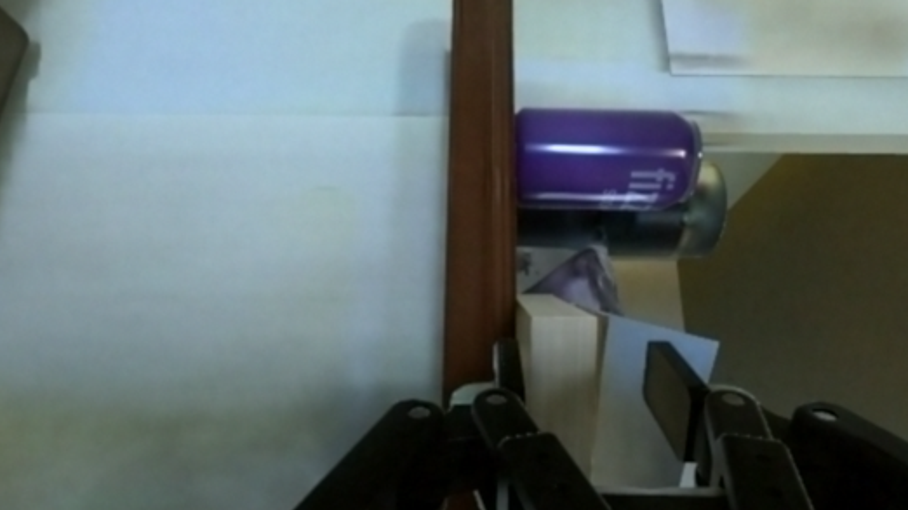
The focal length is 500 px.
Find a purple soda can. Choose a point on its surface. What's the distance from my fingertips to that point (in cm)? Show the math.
Where the fingertips would meet: at (581, 364), depth ≈ 16.9 cm
Purple soda can: at (573, 178), depth ≈ 31.6 cm
Forward = object depth − fingertip depth = 31.6 − 16.9 = 14.7 cm
Right of the fingertips ≈ 2.4 cm
Down from the fingertips ≈ -9.6 cm
Total distance = √(forward² + right² + down²) = √(14.7² + 2.4² + (-9.6)²) = 17.7 cm
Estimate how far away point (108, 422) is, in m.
0.307
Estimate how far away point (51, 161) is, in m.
0.363
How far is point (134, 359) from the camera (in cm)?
31.8
